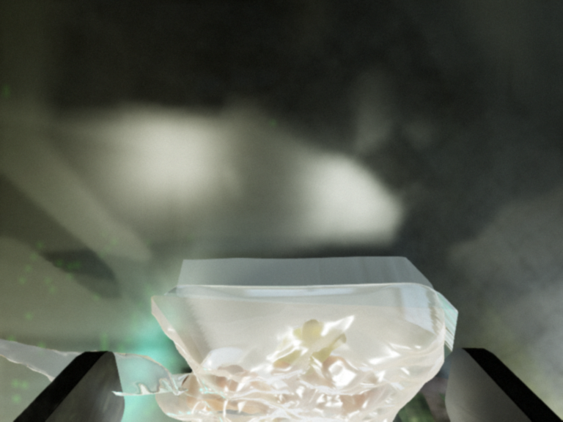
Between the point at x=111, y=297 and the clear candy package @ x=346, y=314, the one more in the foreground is the clear candy package @ x=346, y=314.
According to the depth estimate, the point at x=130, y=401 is 0.133 m from the camera.
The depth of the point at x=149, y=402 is 0.134 m.
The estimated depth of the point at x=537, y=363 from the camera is 0.098 m.
